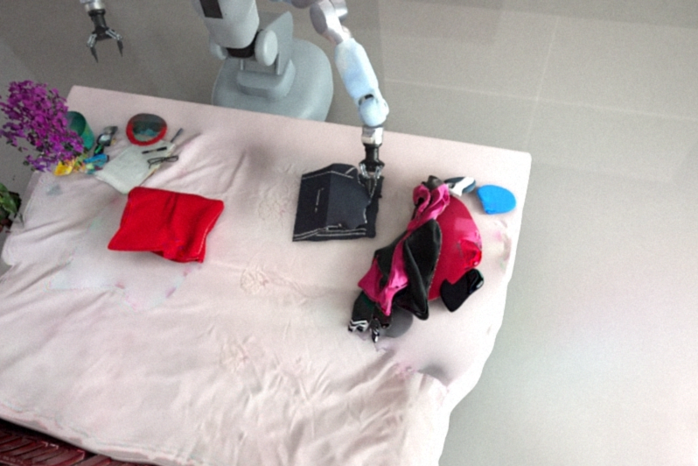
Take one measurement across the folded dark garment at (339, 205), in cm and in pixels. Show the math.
True span ≈ 31.7 cm
Edges: (298, 199), (378, 211)
Span in the image = sqrt((378 - 298)^2 + (211 - 199)^2) = 81 px
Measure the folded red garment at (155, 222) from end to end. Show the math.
True span ≈ 35.0 cm
Edges: (121, 216), (209, 232)
Span in the image = sqrt((209 - 121)^2 + (232 - 216)^2) = 89 px
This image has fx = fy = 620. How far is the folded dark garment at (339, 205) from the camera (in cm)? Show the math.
Distance from the camera = focal length * true span / span in the image = 620 * 31.7 / 81 = 242.6 cm
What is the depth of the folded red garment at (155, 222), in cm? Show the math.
Distance from the camera = focal length * true span / span in the image = 620 * 35.0 / 89 = 243.8 cm
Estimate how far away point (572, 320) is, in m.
2.604
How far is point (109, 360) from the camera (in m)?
2.301
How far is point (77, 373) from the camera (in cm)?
229.2
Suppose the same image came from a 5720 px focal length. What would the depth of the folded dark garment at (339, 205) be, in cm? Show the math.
Distance from the camera = focal length * true span / span in the image = 5720 * 31.7 / 81 = 2238.6 cm
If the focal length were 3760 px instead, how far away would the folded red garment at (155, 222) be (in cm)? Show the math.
Distance from the camera = focal length * true span / span in the image = 3760 * 35.0 / 89 = 1478.7 cm
